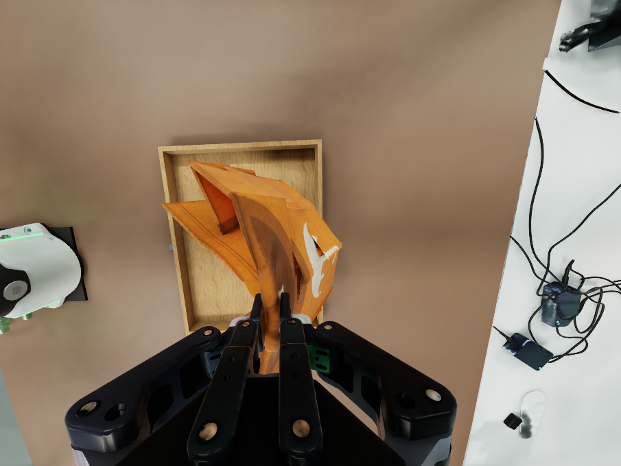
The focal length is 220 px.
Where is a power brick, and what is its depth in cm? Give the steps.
Position in the image: (549, 310)
Edges: (551, 326), (563, 291)
Size in pixels = sqrt((563 - 551)^2 + (326 - 291)^2) = 37 px
Physical size: about 8.5 cm
Distance from the camera = focal length * physical size / size in pixels = 220 * 8.5 / 37 = 50.5 cm
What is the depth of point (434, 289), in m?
0.503
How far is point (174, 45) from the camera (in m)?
0.402
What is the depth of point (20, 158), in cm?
44.1
